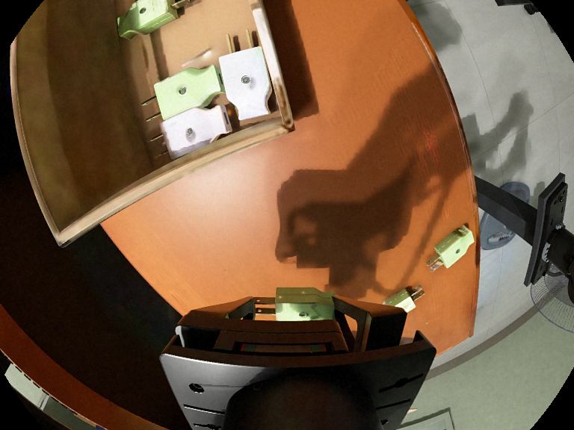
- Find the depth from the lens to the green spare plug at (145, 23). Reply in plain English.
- The distance from the camera to the green spare plug at (145, 23) comes out to 90 mm.
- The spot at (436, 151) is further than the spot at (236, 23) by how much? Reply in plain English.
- Seen from the camera, the spot at (436, 151) lies further off than the spot at (236, 23) by about 51 mm.
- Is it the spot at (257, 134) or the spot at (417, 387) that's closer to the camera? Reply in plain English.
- In the comparison between the spot at (257, 134) and the spot at (417, 387), the closer to the camera is the spot at (417, 387).
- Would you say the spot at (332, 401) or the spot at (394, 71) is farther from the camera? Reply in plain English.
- Of the spot at (332, 401) and the spot at (394, 71), the more remote from the camera is the spot at (394, 71).
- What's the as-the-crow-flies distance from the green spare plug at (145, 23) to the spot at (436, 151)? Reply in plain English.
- The green spare plug at (145, 23) and the spot at (436, 151) are 249 mm apart.
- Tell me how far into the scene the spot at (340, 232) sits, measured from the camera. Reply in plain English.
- Seen from the camera, the spot at (340, 232) lies at a depth of 194 mm.
